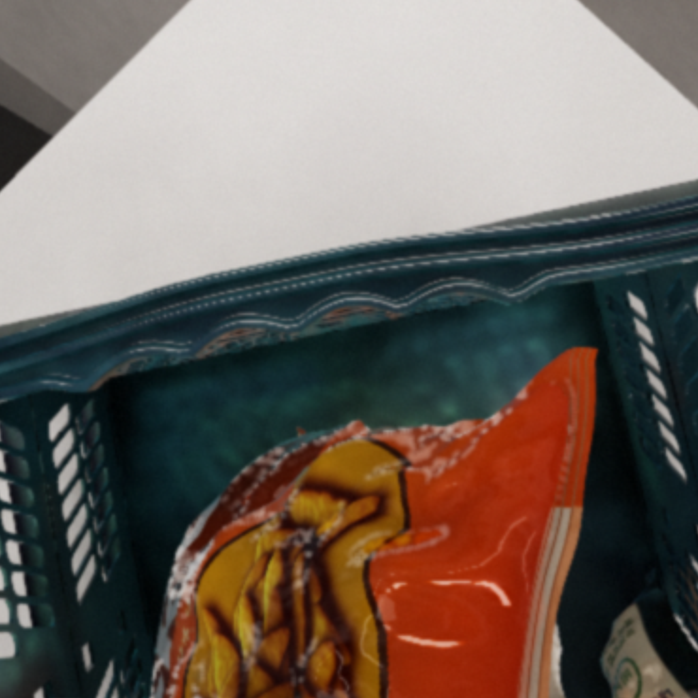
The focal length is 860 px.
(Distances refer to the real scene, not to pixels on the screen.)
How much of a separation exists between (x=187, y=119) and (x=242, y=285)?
187 millimetres

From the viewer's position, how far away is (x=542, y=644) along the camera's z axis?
5.13 inches

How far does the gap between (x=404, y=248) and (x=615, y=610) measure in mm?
209

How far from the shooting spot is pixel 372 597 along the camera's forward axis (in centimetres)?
14.5

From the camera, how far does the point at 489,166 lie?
1.043 feet

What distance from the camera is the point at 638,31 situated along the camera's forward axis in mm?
1047

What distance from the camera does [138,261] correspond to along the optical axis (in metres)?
0.33

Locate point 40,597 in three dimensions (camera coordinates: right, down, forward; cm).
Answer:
(-8.4, 6.6, 24.0)

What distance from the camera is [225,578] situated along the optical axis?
0.610 feet

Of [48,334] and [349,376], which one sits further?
[349,376]

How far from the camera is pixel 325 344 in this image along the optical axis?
31.6cm

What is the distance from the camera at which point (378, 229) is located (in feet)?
1.05

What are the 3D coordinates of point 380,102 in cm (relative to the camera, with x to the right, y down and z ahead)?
(1.2, -9.4, 32.0)

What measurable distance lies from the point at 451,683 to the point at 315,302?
6.6 centimetres

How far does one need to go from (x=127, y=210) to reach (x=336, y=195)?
8.0cm

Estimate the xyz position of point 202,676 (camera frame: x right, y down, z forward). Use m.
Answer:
(-0.030, 0.066, 0.184)

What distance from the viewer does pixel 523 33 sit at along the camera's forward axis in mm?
317

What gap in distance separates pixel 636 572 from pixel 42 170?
0.865 ft

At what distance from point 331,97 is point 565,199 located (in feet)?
0.31
